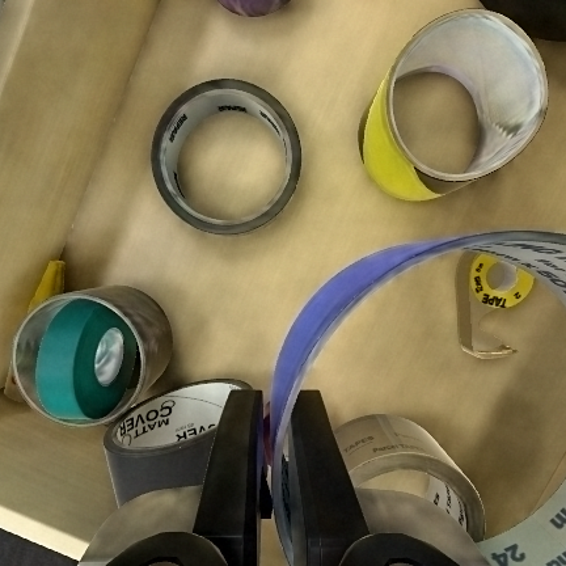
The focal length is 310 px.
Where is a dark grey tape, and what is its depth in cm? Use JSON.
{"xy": [195, 108], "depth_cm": 19.6}
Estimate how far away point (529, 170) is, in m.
0.216
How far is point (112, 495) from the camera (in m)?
0.186
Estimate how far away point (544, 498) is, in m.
0.111
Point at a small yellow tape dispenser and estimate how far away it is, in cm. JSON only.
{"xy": [503, 287], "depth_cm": 21.6}
